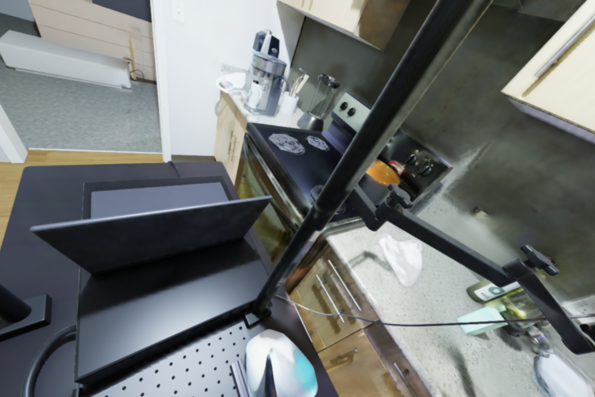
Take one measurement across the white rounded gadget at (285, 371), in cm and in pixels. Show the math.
Real size ≈ 14.5 cm
Opposite edges: (246, 371), (314, 371)
Size in pixels = 314 - 246 = 68 px
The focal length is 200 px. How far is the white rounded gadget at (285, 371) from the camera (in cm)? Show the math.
Depth = focal length · real size / size in pixels = 200 · 14.5 / 68 = 42.6 cm
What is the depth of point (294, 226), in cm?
78.0
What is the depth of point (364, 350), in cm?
73.2
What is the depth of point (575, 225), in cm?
69.1
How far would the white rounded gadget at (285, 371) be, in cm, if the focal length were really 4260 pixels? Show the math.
Depth = focal length · real size / size in pixels = 4260 · 14.5 / 68 = 908.4 cm
